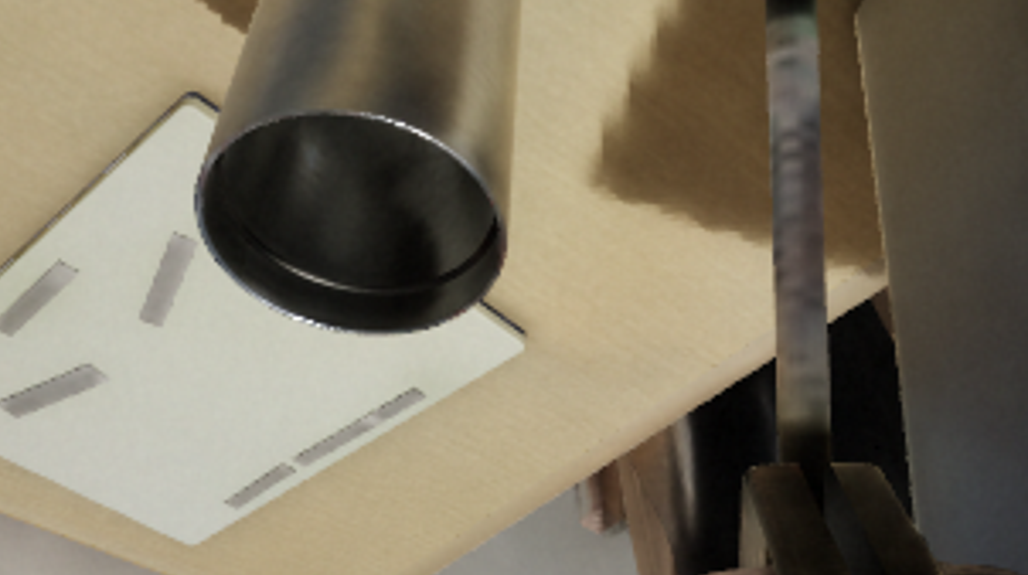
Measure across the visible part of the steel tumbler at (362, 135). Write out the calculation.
True size ≈ 7.6 cm
Endpoints: (214, 127), (513, 145)
Apparent size = sqrt((513 - 214)^2 + (145 - 127)^2) = 300 px
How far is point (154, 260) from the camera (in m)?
0.58
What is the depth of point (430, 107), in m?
0.30
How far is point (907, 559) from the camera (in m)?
0.14
